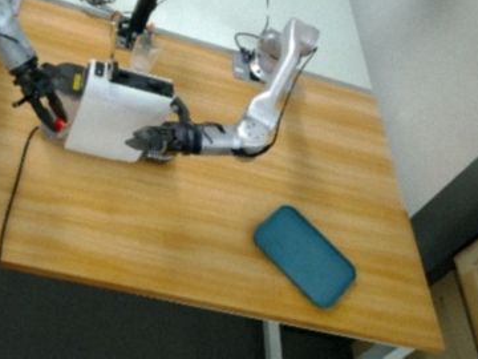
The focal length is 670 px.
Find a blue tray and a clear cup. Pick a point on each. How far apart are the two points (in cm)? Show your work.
Blue tray: at (284, 232), depth: about 158.5 cm
Clear cup: at (148, 57), depth: about 173.0 cm
Difference in the image plane: about 53.3 cm
Depth difference = 173.0 - 158.5 = 14.5 cm
Total distance = sqrt(difference in the image plane^2 + depth difference^2) = sqrt(53.3^2 + 14.5^2) = 55.2 cm
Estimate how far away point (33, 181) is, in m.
1.445
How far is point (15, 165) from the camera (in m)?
1.456
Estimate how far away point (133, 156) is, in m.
1.546
